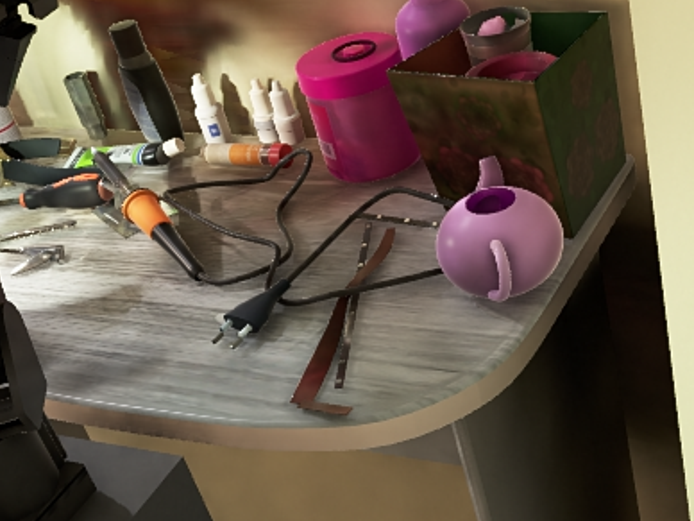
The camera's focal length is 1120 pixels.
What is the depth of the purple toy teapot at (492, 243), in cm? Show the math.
Physical size: about 8.4 cm
Endpoints: (455, 286), (535, 195)
Size in pixels = sqrt((535 - 455)^2 + (286 - 195)^2) = 121 px
Distance = focal length * physical size / size in pixels = 1120 * 8.4 / 121 = 77.8 cm
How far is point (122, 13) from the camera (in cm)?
108.8
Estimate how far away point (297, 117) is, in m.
1.052
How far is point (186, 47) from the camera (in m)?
1.081
